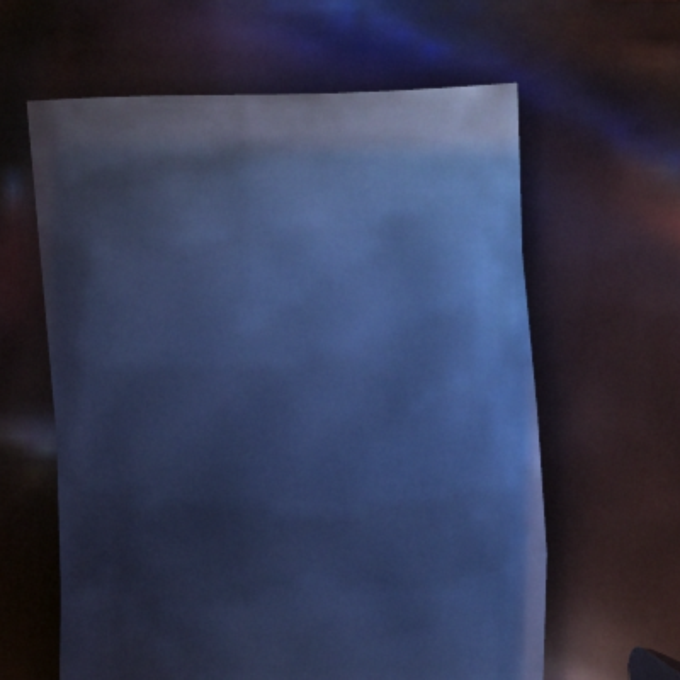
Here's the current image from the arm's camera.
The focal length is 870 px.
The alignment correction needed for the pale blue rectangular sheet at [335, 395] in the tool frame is 0.3 inches to the right and 1.2 inches up.
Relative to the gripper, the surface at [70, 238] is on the left.
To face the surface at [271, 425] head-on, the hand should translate 0.1 inches to the left and 1.1 inches up.
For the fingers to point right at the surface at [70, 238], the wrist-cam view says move up.
